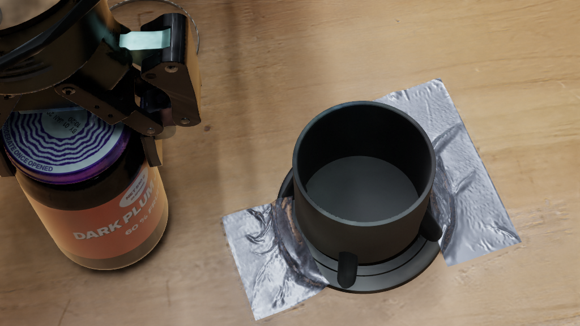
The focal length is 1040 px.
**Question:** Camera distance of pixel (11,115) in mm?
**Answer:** The camera is 522 mm from pixel (11,115).

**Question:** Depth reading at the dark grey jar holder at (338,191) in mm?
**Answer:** It's 644 mm away.

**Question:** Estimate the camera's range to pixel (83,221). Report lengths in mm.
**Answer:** Around 549 mm.

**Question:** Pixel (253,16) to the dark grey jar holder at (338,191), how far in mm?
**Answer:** 149 mm

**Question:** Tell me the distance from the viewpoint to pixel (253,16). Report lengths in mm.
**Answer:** Roughly 716 mm from the viewpoint.

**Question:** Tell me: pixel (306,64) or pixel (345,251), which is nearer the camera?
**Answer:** Pixel (345,251) is closest.

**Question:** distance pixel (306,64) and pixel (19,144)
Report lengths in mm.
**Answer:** About 237 mm.

